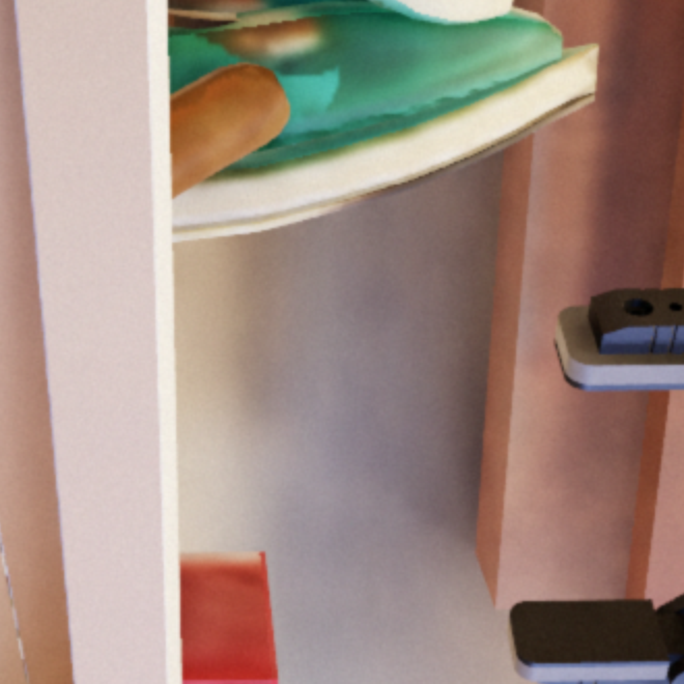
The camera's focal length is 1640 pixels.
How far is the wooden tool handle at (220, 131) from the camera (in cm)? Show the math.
Actual span ≈ 3.2 cm
Edge pixels: (192, 83), (237, 159)
Span in pixels = √((237 - 192)² + (159 - 83)²) = 88 px
Distance = focal length · actual span / span in pixels = 1640 · 3.2 / 88 = 59.6 cm
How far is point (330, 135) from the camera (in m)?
0.65
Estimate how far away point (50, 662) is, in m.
0.33
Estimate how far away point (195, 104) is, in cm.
59.9
